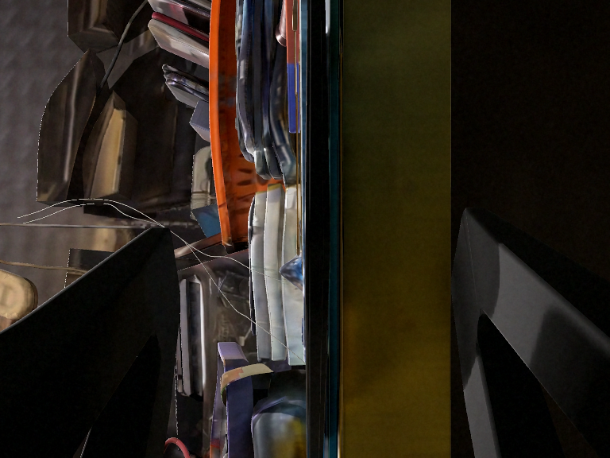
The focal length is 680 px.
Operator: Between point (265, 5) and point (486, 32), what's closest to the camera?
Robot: point (265, 5)
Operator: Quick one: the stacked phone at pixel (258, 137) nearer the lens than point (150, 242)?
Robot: Nope.
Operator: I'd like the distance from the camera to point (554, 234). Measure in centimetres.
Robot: 63.8
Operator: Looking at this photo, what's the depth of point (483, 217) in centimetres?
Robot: 8.4
